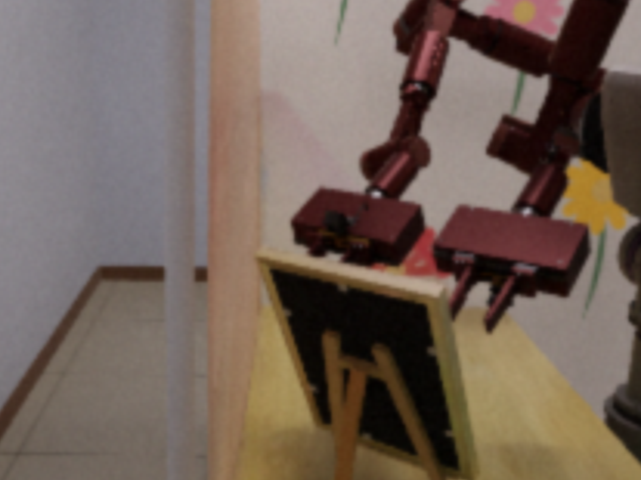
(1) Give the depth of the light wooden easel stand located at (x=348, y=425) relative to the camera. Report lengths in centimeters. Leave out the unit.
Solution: 93.0
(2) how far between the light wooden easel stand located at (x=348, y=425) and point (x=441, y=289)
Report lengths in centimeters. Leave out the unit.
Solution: 22.0
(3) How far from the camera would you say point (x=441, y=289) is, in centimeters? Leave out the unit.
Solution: 81.3
